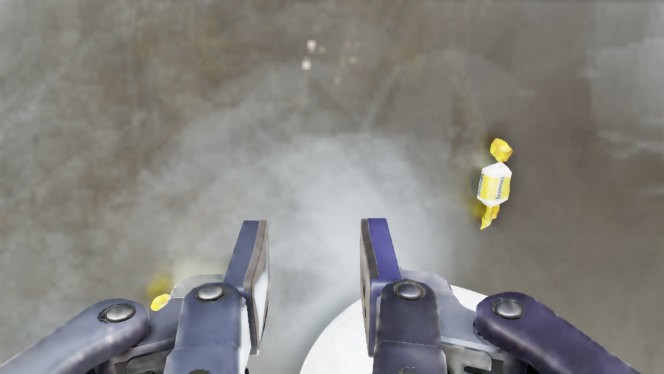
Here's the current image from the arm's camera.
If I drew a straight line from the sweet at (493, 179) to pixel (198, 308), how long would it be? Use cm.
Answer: About 22.2 centimeters
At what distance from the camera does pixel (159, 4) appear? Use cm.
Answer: About 20.9 centimeters
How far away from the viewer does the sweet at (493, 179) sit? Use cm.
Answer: About 29.8 centimeters
